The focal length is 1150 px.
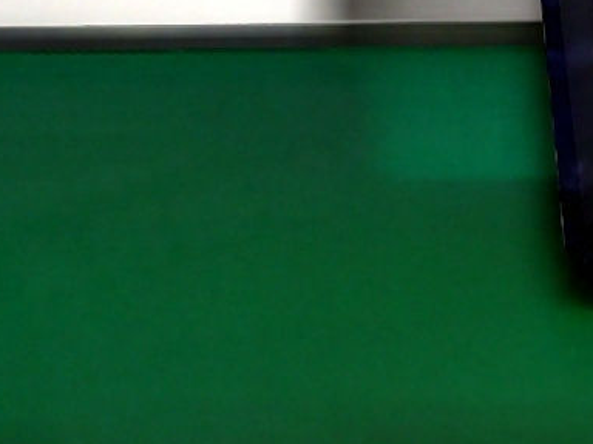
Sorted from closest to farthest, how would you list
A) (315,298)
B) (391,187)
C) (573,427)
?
(573,427)
(315,298)
(391,187)

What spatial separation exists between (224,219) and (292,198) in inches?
0.62

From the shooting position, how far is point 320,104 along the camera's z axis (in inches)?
10.73

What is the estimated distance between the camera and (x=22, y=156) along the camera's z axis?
263 millimetres

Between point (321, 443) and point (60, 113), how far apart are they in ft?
0.367

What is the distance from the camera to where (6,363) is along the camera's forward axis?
0.220 m

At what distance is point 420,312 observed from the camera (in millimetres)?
226

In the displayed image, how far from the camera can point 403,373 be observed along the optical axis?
21.6 centimetres

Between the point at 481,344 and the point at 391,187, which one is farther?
the point at 391,187

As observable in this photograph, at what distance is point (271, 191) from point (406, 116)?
40 millimetres

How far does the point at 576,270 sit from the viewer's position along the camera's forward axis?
0.233 m

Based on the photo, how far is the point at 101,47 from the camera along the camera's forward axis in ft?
0.951

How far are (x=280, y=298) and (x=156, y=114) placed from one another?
0.065 meters

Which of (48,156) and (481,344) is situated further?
(48,156)

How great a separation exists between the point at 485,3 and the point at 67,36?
10.4 cm

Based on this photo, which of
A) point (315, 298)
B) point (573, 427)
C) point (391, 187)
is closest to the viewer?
point (573, 427)

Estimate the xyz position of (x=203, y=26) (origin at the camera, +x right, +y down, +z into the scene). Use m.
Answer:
(-0.023, -0.048, 0.285)

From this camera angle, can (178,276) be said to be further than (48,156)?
No

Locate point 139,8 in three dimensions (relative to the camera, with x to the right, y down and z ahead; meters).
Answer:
(-0.039, -0.053, 0.290)

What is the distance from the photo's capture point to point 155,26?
28.5cm

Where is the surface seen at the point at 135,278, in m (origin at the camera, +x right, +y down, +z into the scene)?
(-0.033, 0.012, 0.235)

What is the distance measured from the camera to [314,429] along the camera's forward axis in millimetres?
207
